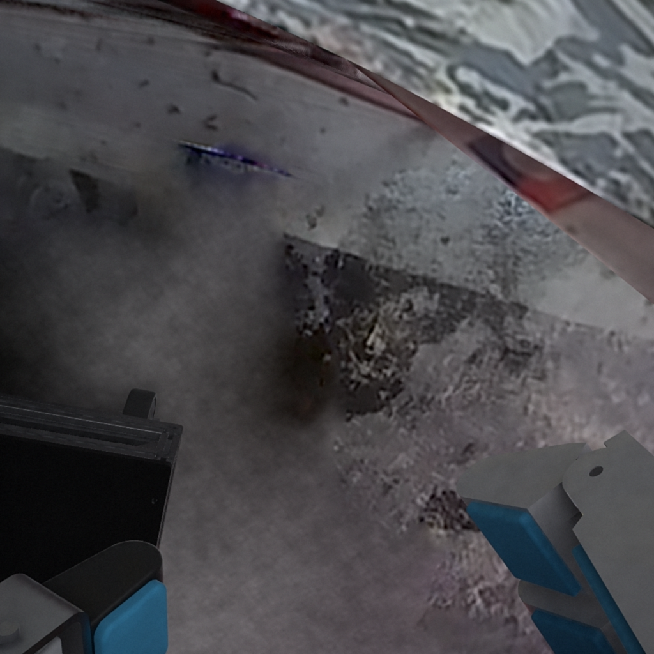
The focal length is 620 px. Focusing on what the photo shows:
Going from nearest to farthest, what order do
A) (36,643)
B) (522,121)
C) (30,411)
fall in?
1. (36,643)
2. (522,121)
3. (30,411)

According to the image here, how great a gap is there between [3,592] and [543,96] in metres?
0.229

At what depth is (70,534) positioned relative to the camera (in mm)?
904

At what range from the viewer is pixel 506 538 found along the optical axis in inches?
5.29

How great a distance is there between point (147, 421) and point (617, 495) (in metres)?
0.961

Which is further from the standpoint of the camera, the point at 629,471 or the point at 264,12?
the point at 264,12

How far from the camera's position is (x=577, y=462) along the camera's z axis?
0.126 meters

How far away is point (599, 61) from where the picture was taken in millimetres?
233

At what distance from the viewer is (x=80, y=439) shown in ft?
2.945

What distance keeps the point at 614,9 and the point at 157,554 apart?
0.237 m

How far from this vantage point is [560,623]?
0.139m

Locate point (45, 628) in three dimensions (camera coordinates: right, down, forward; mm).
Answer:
(-53, 56, 117)

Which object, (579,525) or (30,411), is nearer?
(579,525)

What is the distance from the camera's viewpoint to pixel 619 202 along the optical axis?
251 millimetres

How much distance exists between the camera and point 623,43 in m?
0.232

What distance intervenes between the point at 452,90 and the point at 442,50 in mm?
14

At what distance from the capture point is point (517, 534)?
13.0 cm

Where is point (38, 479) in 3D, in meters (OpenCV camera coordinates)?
(-0.405, 0.214, 0.875)

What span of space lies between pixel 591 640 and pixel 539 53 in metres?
0.194

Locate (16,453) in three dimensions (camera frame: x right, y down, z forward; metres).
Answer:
(-0.429, 0.174, 0.862)

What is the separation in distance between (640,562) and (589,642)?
4.9cm

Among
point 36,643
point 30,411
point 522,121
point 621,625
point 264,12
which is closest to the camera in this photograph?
point 621,625

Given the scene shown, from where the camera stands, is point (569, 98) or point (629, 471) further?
point (569, 98)
